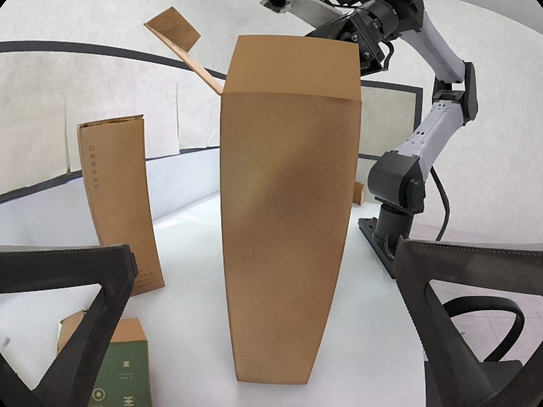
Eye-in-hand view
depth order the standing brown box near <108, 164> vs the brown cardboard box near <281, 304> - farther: the standing brown box
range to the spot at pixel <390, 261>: 303 mm
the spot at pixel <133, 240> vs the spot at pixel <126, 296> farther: the spot at pixel <133, 240>
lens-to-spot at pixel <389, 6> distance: 197 mm
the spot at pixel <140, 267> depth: 234 mm
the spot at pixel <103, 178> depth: 187 mm
